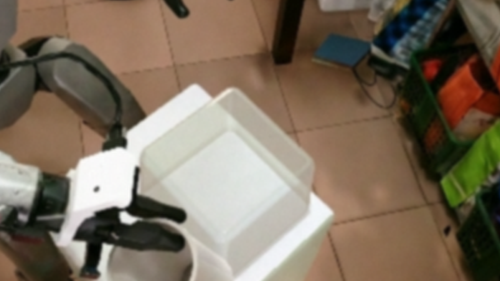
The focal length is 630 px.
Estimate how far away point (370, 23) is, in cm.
206.3
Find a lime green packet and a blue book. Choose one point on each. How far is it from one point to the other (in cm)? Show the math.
Lime green packet: pixel (471, 172), depth ≈ 154.8 cm
Blue book: pixel (335, 53), depth ≈ 195.1 cm
Difference across the image ≈ 44.6 cm
Depth difference = 195.1 − 154.8 = 40.3 cm
Distance = √(difference across the image² + depth difference²) = √(44.6² + 40.3²) = 60.1 cm
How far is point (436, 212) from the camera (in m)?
1.73
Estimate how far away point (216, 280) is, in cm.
62.5
